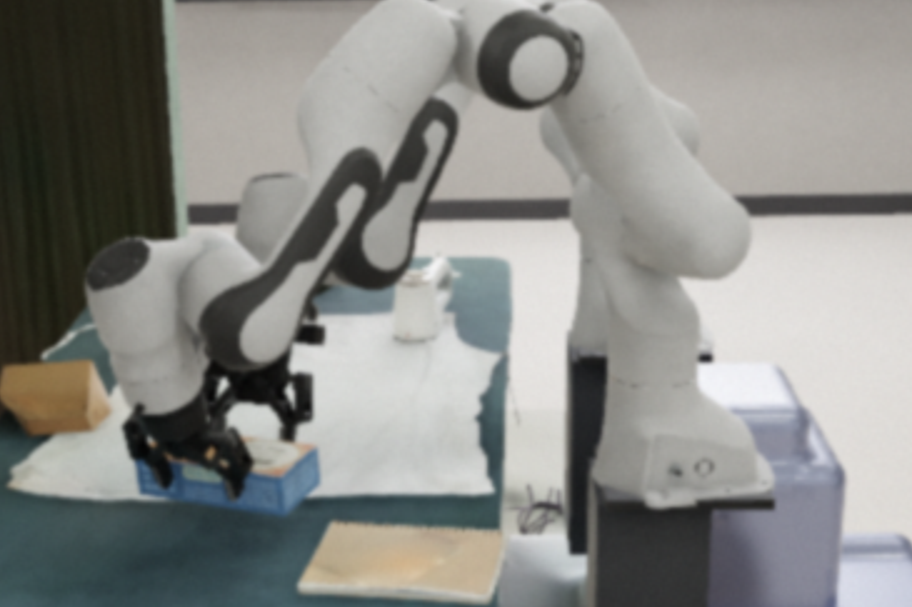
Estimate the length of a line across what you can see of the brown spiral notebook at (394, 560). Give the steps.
Actual span ≈ 21.1 cm
Opposite edges: (315, 556), (499, 567)
Span in the image = √((499 − 315)² + (567 − 556)²) = 184 px
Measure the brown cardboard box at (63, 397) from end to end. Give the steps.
Actual span ≈ 14.4 cm
Opposite edges: (2, 402), (107, 394)
Span in the image = √((107 − 2)² + (402 − 394)²) = 105 px
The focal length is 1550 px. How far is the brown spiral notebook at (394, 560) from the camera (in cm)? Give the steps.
Distance from the camera = focal length × actual span ÷ span in the image = 1550 × 21.1 ÷ 184 = 177.7 cm
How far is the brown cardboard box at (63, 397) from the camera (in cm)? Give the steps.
Distance from the camera = focal length × actual span ÷ span in the image = 1550 × 14.4 ÷ 105 = 212.6 cm
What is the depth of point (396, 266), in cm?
180.3
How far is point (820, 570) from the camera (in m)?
2.130
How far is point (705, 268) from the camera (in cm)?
174.5
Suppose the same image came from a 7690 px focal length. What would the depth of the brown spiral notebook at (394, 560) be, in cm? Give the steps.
Distance from the camera = focal length × actual span ÷ span in the image = 7690 × 21.1 ÷ 184 = 881.8 cm
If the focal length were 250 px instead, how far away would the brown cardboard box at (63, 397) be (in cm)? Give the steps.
Distance from the camera = focal length × actual span ÷ span in the image = 250 × 14.4 ÷ 105 = 34.3 cm
